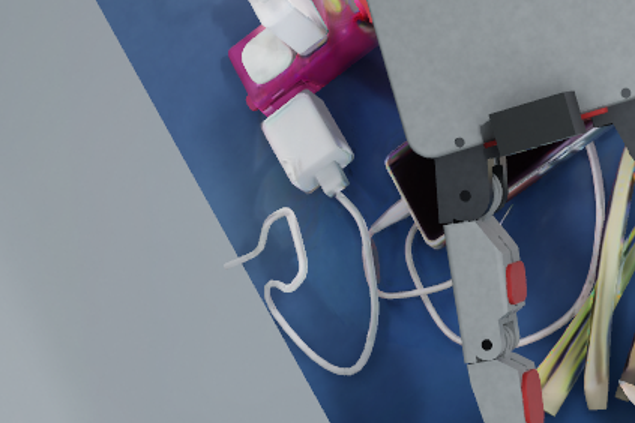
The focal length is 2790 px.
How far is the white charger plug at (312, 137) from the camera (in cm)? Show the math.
Real size ≈ 4.5 cm
Endpoints: (277, 158), (336, 124)
Size in pixels = sqrt((336 - 277)^2 + (158 - 124)^2) = 68 px
Depth = focal length * real size / size in pixels = 2790 * 4.5 / 68 = 184.6 cm
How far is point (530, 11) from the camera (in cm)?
139.9
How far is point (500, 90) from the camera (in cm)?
140.8
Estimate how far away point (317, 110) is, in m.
1.849
